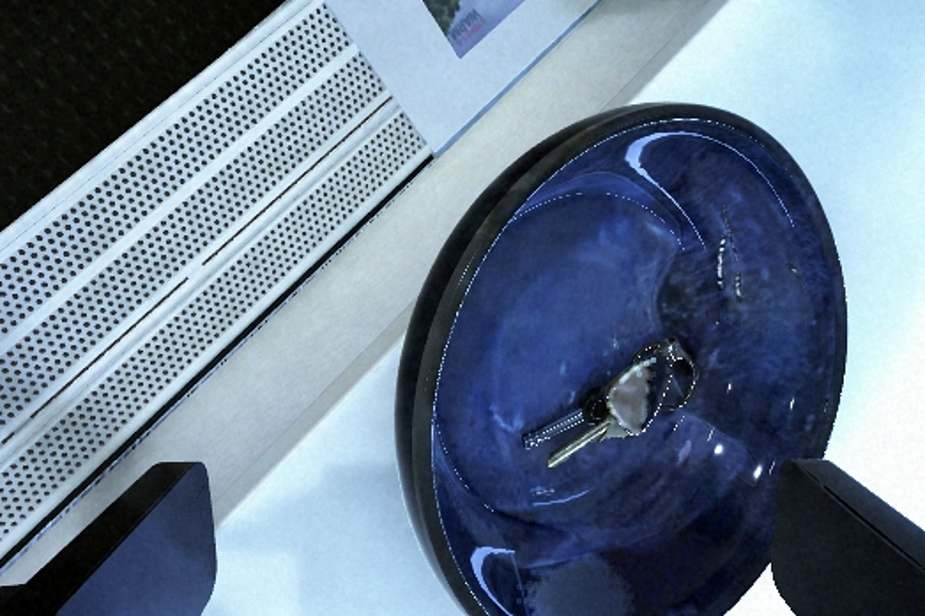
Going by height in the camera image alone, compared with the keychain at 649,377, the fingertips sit lower.
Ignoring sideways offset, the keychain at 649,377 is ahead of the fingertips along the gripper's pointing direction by 14.8cm.
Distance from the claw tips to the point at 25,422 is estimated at 31.0cm.
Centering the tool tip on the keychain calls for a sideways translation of 7.3cm right.
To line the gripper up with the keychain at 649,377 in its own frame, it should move 7.3cm right and 2.9cm down.
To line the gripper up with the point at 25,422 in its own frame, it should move 22.7cm left and 6.9cm down.
